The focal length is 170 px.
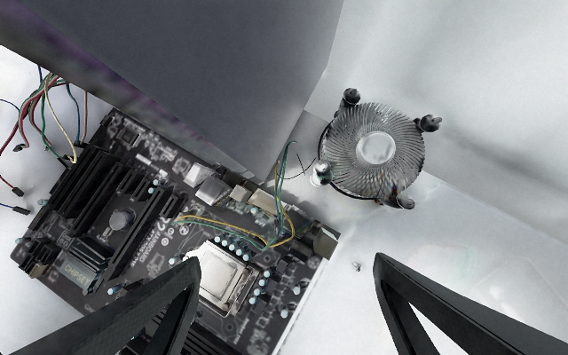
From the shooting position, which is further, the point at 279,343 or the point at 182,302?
the point at 279,343

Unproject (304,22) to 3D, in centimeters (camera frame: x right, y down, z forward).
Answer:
(1.2, -8.6, 9.7)

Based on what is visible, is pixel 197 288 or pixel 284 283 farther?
pixel 284 283

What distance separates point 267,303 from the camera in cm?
17.7

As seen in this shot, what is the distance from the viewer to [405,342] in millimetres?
66

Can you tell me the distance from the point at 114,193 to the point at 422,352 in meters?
0.287

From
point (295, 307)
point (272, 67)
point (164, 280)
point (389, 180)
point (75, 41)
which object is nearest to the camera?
point (75, 41)

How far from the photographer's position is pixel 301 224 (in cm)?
17.6

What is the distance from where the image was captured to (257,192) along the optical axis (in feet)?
0.592

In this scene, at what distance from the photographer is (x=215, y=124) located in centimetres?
6.8

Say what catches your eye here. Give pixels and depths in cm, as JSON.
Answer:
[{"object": "cream wire", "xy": [47, 82], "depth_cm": 14.8}, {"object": "silver cpu cooler", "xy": [378, 179], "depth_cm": 15.5}, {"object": "green wire", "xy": [59, 158], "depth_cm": 20.4}]

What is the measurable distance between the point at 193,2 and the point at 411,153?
18.1cm

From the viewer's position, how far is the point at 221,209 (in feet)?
0.629

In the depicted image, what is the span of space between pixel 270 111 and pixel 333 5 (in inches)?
3.80

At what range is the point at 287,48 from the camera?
0.305 ft

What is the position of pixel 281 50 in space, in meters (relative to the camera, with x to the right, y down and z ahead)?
(-0.001, -0.064, 0.088)

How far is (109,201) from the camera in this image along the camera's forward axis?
20.1cm
